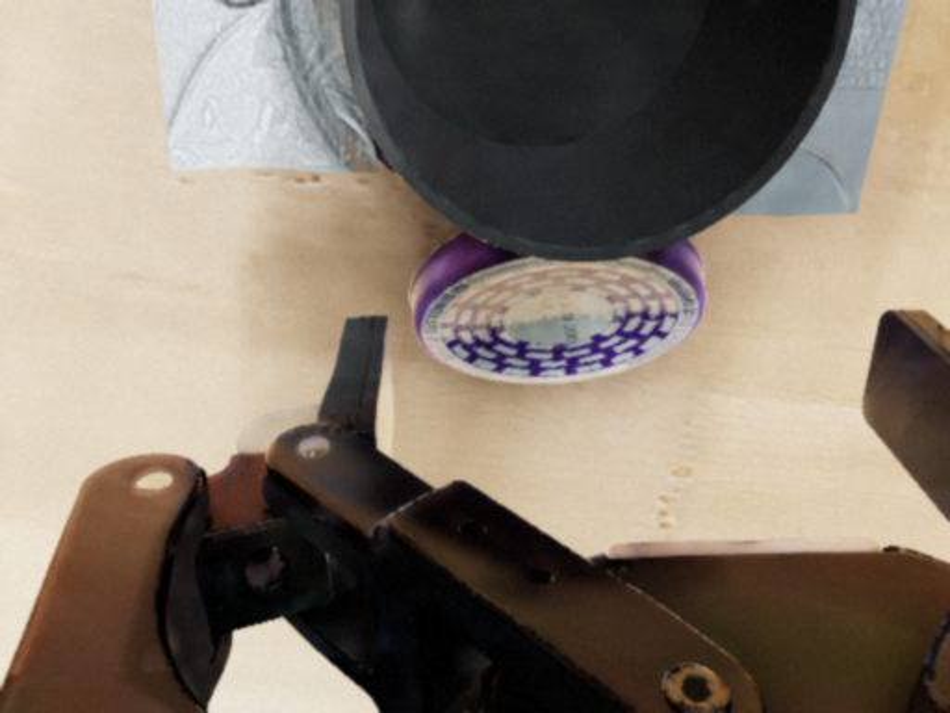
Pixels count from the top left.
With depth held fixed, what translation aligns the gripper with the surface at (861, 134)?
Right by 68 millimeters; up by 19 millimeters
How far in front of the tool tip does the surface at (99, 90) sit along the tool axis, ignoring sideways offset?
Roughly 58 millimeters
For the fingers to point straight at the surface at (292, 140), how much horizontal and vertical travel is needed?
Left by 66 millimeters; up by 20 millimeters
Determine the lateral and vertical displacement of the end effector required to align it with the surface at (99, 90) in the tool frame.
Left by 107 millimeters; up by 32 millimeters
